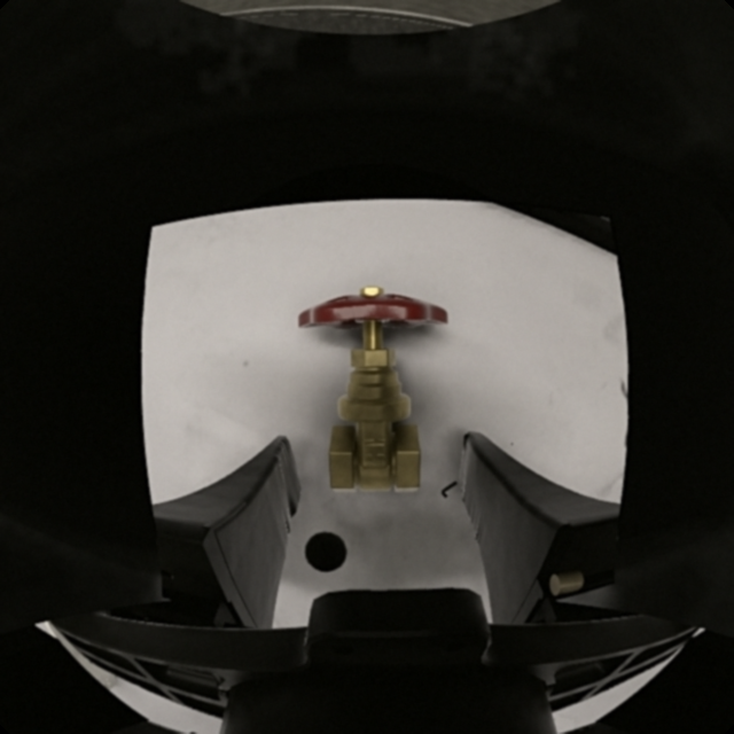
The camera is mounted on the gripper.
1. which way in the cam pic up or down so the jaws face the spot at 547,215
Up
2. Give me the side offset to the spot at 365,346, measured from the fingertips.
Left: 6 mm
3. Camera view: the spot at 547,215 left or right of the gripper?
Right
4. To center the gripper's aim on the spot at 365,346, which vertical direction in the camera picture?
Up
